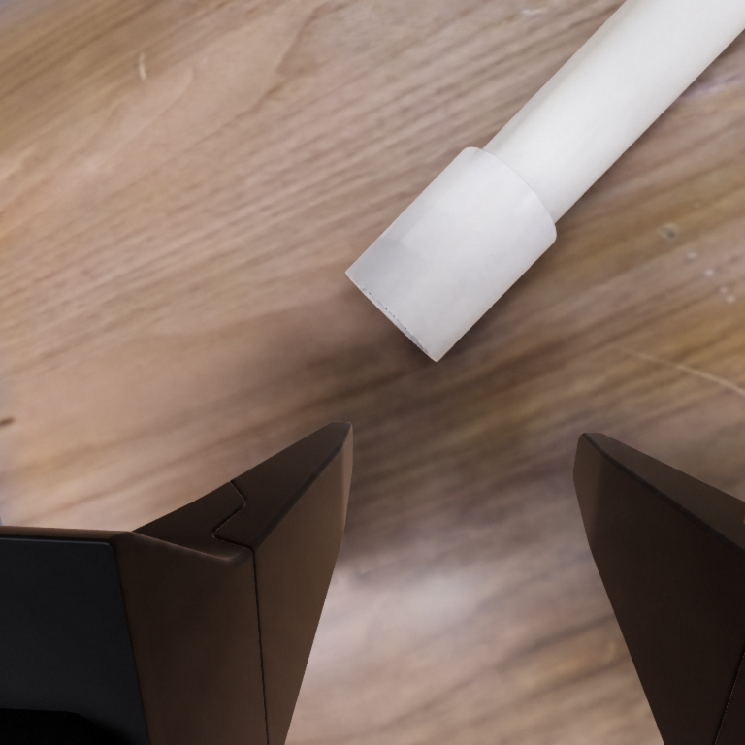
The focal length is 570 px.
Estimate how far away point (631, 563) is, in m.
0.085
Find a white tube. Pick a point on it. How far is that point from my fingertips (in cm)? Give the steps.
Where the fingertips would meet: pixel (463, 453), depth ≈ 11.1 cm
White tube: pixel (480, 216), depth ≈ 13.3 cm
Forward = object depth − fingertip depth = 13.3 − 11.1 = 2.2 cm
Right of the fingertips ≈ 0.6 cm
Down from the fingertips ≈ -5.2 cm
Straight-line distance = √(forward² + right² + down²) = √(2.2² + 0.6² + (-5.2)²) = 5.7 cm
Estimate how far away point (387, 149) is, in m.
0.175
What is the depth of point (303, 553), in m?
0.077
